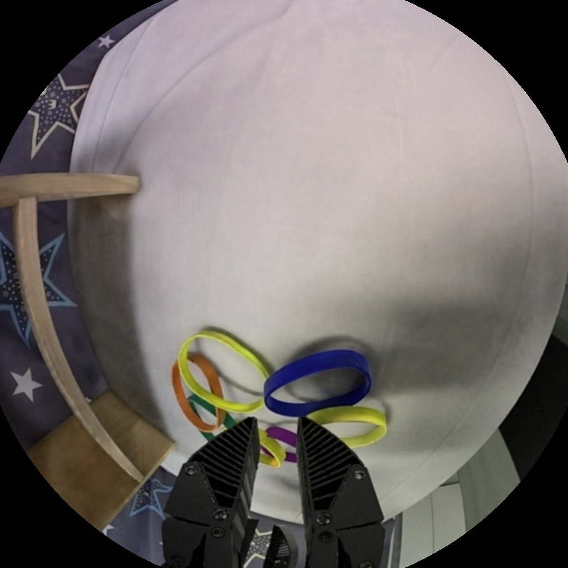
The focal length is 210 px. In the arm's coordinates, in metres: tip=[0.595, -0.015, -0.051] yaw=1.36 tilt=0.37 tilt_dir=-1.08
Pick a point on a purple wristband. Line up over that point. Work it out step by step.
Purple wristband: at (291, 436)
Going straight down, the gripper lands at: (296, 384)
Gap right in the image ≈ 0.001 m
Gap up in the image ≈ -0.045 m
Image right, in the arm's axes = (cos(yaw), sin(yaw)) = (cos(1.36), sin(1.36)) = (0.209, 0.978)
Image up, in the arm's axes = (-sin(yaw), cos(yaw)) = (-0.978, 0.209)
Move = gap right × image right + gap up × image up = 0.001 × (0.209, 0.978) + (-0.045) × (-0.978, 0.209) = (0.044, -0.008) m
New position = tip + move = (0.595, -0.015) + (0.044, -0.008) = (0.639, -0.023) m
Length of the move = √(0.044² + (-0.008)²) = 0.045 m
Lined up before moving (within 0.02 m)? 0.045 ≥ 0.02, so no
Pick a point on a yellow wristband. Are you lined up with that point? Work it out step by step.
Yellow wristband: at (374, 435)
Going straight down, the gripper lands at: (296, 384)
Gap right in the image ≈ 0.069 m
Gap up in the image ≈ -0.045 m
Image right, in the arm's axes = (cos(yaw), sin(yaw)) = (cos(1.36), sin(1.36)) = (0.209, 0.978)
Image up, in the arm's axes = (-sin(yaw), cos(yaw)) = (-0.978, 0.209)
Move = gap right × image right + gap up × image up = 0.069 × (0.209, 0.978) + (-0.045) × (-0.978, 0.209) = (0.058, 0.058) m
New position = tip + move = (0.595, -0.015) + (0.058, 0.058) = (0.653, 0.043) m
Length of the move = √(0.058² + 0.058²) = 0.082 m
Lined up (within 0.02 m)? 0.082 ≥ 0.02, so no
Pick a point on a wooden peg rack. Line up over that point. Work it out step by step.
Wooden peg rack: at (124, 450)
Going straight down, the gripper lands at: (296, 384)
Gap right in the image ≈ -0.262 m
Gap up in the image ≈ -0.207 m
Image right, in the arm's axes = (cos(yaw), sin(yaw)) = (cos(1.36), sin(1.36)) = (0.209, 0.978)
Image up, in the arm's axes = (-sin(yaw), cos(yaw)) = (-0.978, 0.209)
Move = gap right × image right + gap up × image up = -0.262 × (0.209, 0.978) + (-0.207) × (-0.978, 0.209) = (0.148, -0.299) m
New position = tip + move = (0.595, -0.015) + (0.148, -0.299) = (0.743, -0.314) m
Length of the move = √(0.148² + (-0.299)²) = 0.334 m
Lined up before moving (within 0.02 m)? 0.334 ≥ 0.02, so no
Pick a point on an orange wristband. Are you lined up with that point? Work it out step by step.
Orange wristband: at (176, 373)
Going straight down, the gripper lands at: (296, 384)
Gap right in the image ≈ -0.113 m
Gap up in the image ≈ -0.016 m, after correcting for the viewing angle (in raw pixels, the point is above the landing spot)
Image right, in the arm's axes = (cos(yaw), sin(yaw)) = (cos(1.36), sin(1.36)) = (0.209, 0.978)
Image up, in the arm's axes = (-sin(yaw), cos(yaw)) = (-0.978, 0.209)
Move = gap right × image right + gap up × image up = -0.113 × (0.209, 0.978) + (-0.016) × (-0.978, 0.209) = (-0.008, -0.114) m
New position = tip + move = (0.595, -0.015) + (-0.008, -0.114) = (0.587, -0.129) m
Length of the move = √((-0.008)² + (-0.114)²) = 0.114 m
Lined up (within 0.02 m)? 0.114 ≥ 0.02, so no
